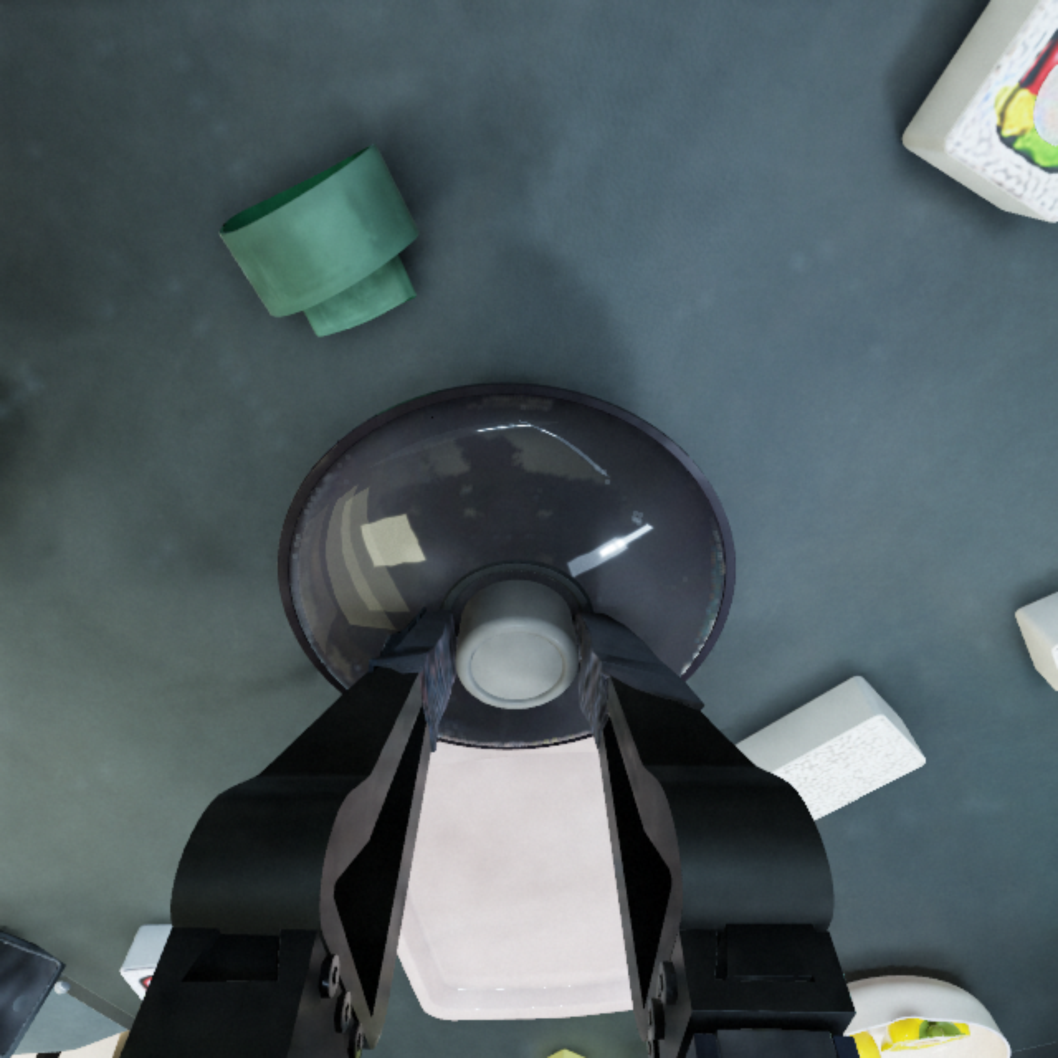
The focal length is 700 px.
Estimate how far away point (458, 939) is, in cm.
35.7
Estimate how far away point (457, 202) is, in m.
0.177
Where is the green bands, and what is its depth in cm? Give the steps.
Location: (305, 230)
Opposite edges: (256, 291), (409, 212)
Apparent span = sqrt((409 - 256)^2 + (291 - 212)^2) = 172 px
Real span: about 4.1 cm
Distance = focal length * real span / apparent span = 700 * 4.1 / 172 = 16.7 cm
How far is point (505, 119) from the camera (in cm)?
16.7
